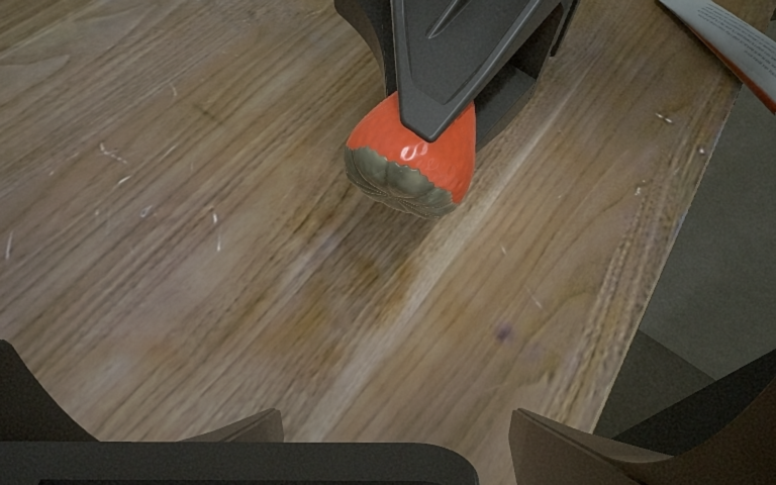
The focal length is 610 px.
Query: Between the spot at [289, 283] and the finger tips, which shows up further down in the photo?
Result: the finger tips
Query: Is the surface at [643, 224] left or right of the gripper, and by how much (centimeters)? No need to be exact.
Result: right by 16 centimeters
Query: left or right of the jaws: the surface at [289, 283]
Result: left
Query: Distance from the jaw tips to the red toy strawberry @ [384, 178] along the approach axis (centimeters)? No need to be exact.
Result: 6 centimeters
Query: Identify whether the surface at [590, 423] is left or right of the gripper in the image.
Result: right
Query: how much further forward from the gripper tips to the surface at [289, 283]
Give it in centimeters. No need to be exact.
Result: 14 centimeters
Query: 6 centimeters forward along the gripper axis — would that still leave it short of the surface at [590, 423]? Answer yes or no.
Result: yes
